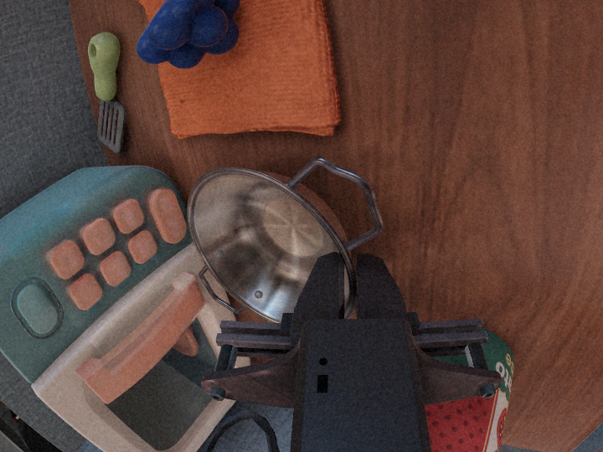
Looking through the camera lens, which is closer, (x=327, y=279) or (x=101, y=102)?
(x=327, y=279)

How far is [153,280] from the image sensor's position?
7.73 inches

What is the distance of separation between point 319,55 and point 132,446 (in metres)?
0.258

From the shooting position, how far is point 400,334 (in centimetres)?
7.7

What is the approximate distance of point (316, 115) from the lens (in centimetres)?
13.3

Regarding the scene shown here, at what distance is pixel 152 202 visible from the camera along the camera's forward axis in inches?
7.68

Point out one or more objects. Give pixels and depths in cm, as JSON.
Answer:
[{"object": "blue fruit", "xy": [207, 28], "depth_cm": 10.5}, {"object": "silver pot", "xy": [239, 243], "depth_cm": 20.0}]

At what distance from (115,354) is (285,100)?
0.154 m

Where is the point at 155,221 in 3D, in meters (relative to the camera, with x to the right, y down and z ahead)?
(-0.091, -0.003, 0.201)

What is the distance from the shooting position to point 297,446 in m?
0.057

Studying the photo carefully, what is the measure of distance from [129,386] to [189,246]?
100mm

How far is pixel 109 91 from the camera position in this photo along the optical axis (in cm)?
19.4

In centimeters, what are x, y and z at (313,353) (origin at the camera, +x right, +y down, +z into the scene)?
(0.2, 2.9, 7.5)

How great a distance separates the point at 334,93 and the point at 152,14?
0.368 ft

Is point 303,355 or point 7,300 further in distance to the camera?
point 7,300

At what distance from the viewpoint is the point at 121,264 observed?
0.180m

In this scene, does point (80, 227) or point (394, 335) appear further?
point (80, 227)

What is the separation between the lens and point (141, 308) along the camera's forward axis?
0.189 m
